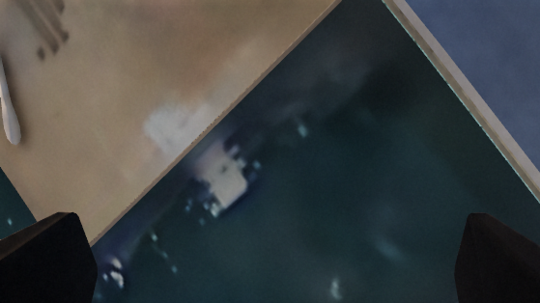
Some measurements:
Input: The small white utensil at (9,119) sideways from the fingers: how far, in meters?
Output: 0.111 meters to the left
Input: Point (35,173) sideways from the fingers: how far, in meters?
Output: 0.104 meters to the left
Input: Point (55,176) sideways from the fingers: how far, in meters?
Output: 0.094 meters to the left
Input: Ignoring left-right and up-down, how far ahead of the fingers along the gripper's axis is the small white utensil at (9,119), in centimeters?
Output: approx. 10.8 centimeters
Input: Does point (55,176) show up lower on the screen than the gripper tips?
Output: no
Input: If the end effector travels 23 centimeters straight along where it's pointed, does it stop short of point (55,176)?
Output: no
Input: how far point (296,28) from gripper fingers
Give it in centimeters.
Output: approx. 8.1 centimeters
